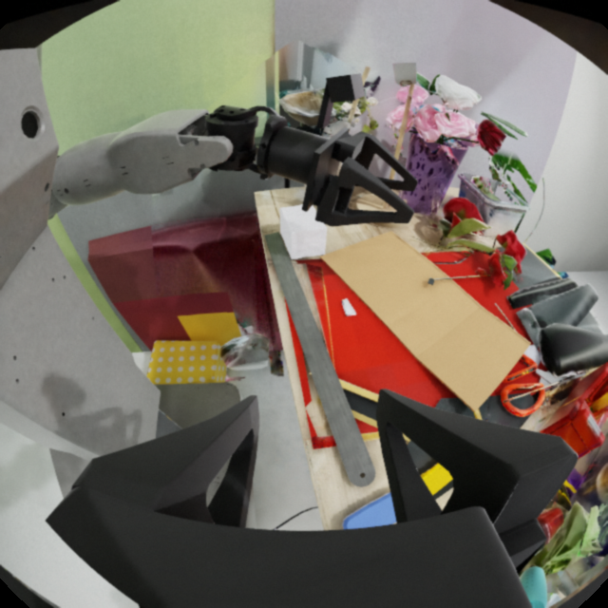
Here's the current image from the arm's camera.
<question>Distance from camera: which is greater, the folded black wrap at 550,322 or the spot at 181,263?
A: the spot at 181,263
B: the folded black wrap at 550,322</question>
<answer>A</answer>
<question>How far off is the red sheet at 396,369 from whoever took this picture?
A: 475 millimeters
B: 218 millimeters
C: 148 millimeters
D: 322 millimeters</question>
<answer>D</answer>
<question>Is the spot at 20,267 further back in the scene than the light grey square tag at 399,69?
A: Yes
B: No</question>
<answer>B</answer>
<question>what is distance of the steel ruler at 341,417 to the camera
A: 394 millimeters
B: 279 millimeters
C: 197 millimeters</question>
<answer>B</answer>
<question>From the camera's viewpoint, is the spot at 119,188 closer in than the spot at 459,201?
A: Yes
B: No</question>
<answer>A</answer>
